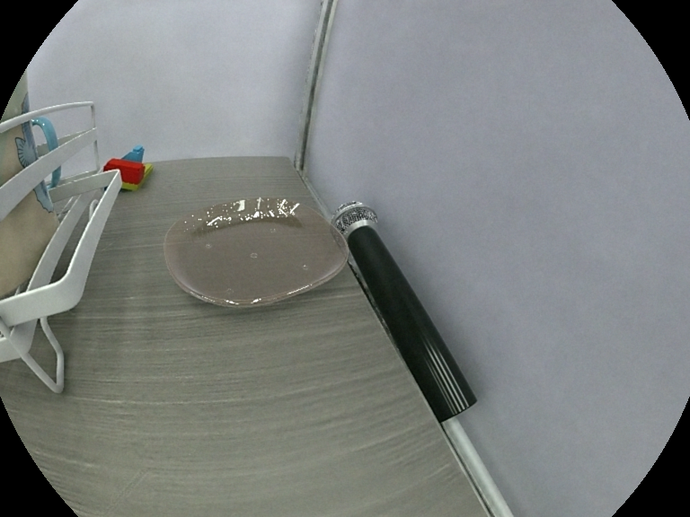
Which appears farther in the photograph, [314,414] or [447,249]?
[447,249]

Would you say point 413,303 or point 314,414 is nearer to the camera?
point 314,414

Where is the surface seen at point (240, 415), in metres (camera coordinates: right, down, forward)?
(-0.053, 0.079, 0.105)

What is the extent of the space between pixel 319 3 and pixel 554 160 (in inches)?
21.85

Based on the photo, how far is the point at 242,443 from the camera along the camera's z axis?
0.304 ft

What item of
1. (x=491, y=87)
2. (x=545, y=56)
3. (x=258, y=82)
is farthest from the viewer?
(x=258, y=82)

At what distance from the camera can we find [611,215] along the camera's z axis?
71 millimetres

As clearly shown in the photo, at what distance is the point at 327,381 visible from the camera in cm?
13.3

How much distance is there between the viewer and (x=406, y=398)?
0.130m

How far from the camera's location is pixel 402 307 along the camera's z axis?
189 millimetres

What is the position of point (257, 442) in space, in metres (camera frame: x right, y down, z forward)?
(-0.042, 0.088, 0.096)

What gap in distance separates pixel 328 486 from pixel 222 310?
0.414 ft

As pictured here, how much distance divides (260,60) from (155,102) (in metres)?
0.231

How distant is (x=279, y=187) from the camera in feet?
1.149

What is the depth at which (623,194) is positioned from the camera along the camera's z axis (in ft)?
0.207

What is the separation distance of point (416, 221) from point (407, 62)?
0.526 ft

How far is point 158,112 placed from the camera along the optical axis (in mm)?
366
